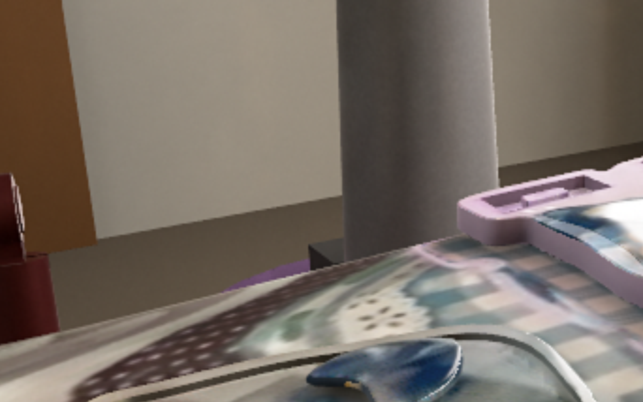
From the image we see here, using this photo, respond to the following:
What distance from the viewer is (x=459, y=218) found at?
0.287 m

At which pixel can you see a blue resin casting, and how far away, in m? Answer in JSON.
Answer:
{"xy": [405, 367], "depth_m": 0.195}

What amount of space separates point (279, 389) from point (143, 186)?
2516 millimetres

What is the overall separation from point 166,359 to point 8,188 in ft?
1.961

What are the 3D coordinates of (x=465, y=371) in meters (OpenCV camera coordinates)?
(0.025, 0.030, 0.200)

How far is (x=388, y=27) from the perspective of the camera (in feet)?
3.669

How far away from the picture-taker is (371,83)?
1143mm

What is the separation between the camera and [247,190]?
2.781 m

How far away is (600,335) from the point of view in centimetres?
22.1

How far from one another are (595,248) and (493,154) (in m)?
0.955

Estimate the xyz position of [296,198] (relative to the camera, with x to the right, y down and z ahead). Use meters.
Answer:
(-0.059, -0.006, 2.835)

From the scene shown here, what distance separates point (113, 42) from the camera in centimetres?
258.1

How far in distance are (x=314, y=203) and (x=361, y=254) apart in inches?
63.84

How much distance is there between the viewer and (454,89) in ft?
3.721

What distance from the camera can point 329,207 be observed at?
278.7 centimetres
